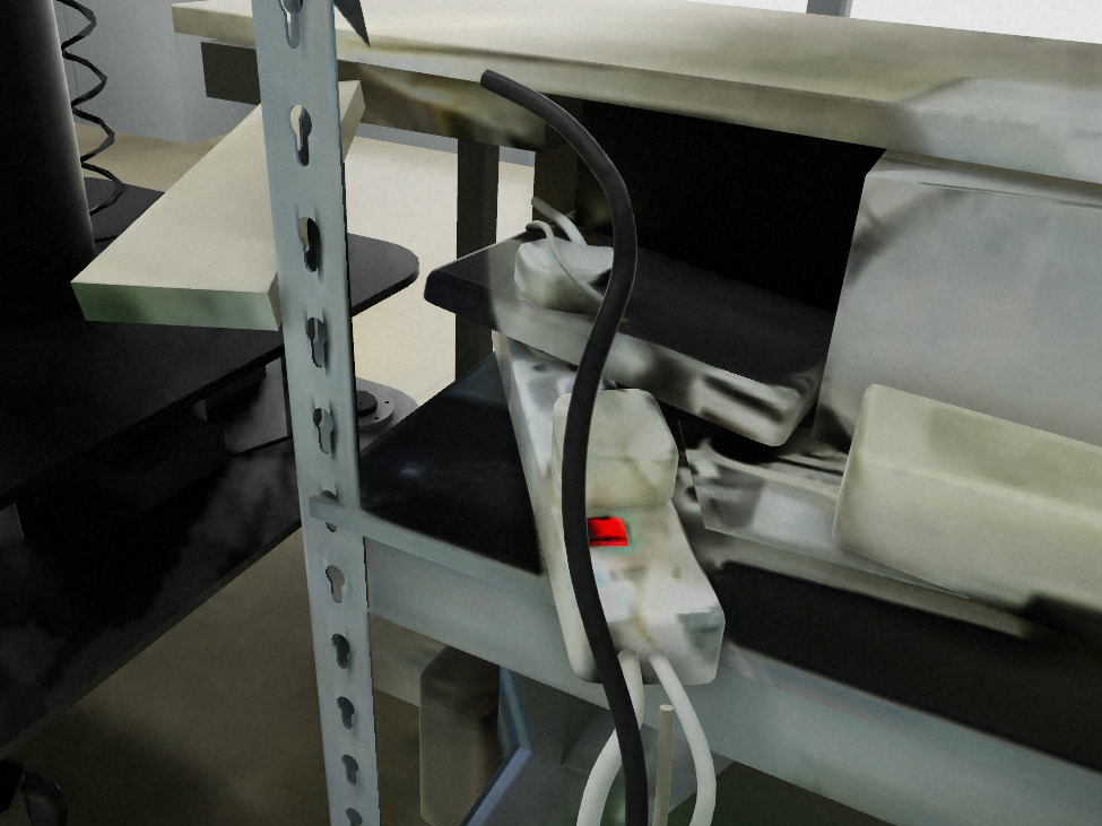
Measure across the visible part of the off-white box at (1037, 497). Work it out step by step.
Actual span ≈ 6.5 cm
Edges: (995, 607), (1062, 436)
Span in the image = √((1062 - 995)² + (607 - 436)²) = 184 px
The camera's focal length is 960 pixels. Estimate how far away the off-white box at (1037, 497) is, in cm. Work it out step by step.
Depth = focal length · actual span / span in the image = 960 · 6.5 / 184 = 33.9 cm
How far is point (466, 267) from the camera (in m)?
0.473
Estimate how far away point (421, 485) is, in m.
0.410
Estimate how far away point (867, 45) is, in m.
0.572
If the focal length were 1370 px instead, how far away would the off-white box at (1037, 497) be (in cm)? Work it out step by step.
Depth = focal length · actual span / span in the image = 1370 · 6.5 / 184 = 48.4 cm
